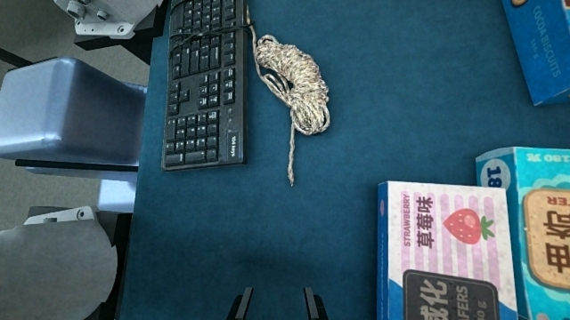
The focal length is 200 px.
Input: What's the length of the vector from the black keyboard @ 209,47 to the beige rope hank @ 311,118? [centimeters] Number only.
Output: 21.2
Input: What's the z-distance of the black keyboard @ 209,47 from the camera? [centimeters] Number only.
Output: 32.4
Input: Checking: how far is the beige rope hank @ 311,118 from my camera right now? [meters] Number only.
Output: 0.254
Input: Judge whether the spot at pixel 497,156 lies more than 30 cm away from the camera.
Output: no
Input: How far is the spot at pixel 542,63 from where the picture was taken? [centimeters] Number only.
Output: 20.9
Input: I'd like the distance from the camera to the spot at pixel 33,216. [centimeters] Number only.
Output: 34.8
